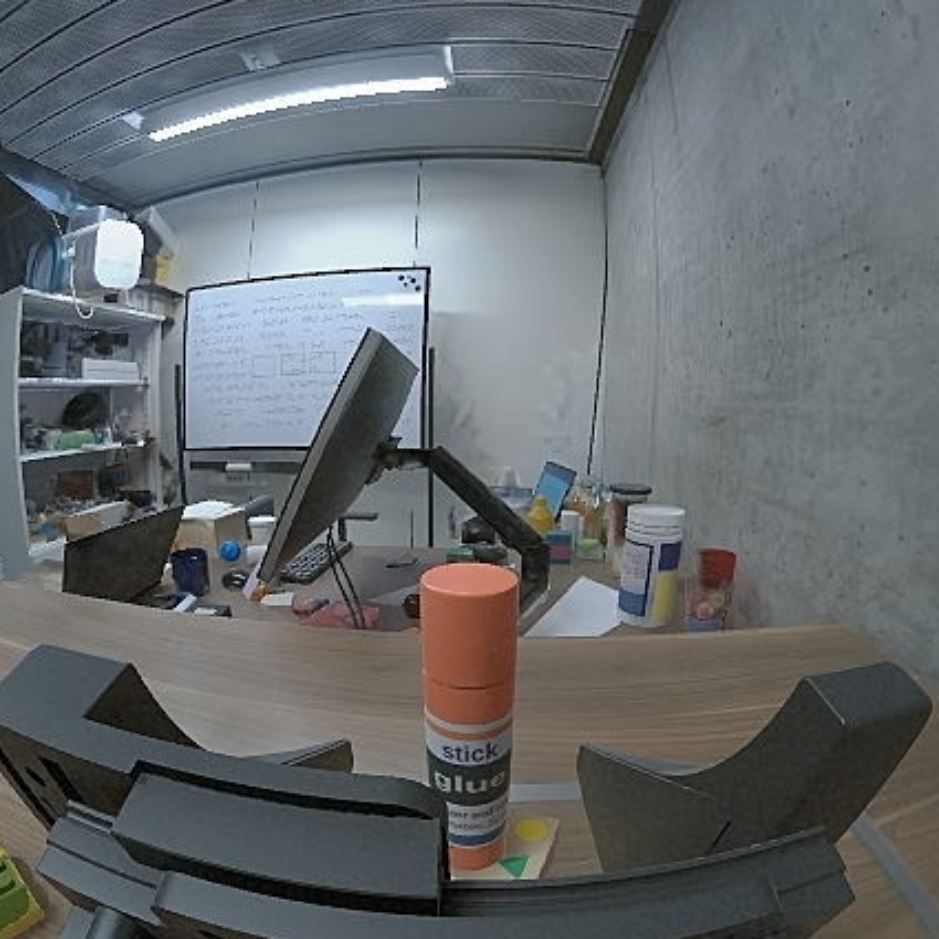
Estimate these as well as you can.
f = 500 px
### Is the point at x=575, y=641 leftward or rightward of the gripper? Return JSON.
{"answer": "right"}

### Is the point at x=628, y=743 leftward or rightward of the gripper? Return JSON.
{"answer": "right"}

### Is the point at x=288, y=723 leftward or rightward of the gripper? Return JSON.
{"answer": "left"}

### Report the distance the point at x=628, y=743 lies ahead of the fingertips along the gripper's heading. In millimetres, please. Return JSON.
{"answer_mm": 151}

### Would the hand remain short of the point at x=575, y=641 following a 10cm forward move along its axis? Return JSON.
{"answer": true}

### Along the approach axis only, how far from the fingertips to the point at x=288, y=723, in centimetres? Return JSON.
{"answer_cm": 17.2}

